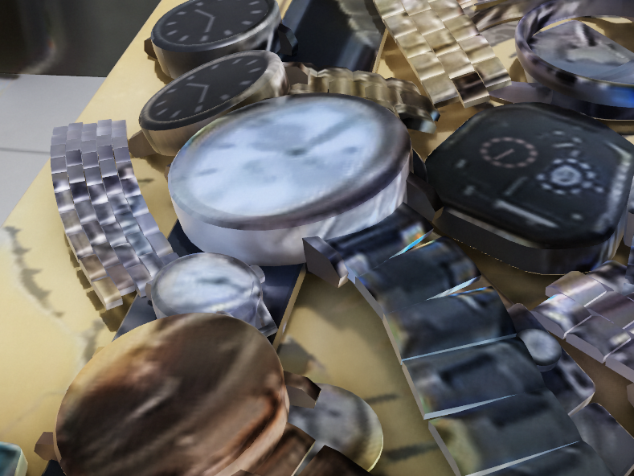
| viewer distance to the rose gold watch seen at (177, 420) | 0.15 m |
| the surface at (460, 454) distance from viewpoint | 0.16 m |
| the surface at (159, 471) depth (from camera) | 0.14 m |
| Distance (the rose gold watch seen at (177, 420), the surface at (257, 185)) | 0.06 m |
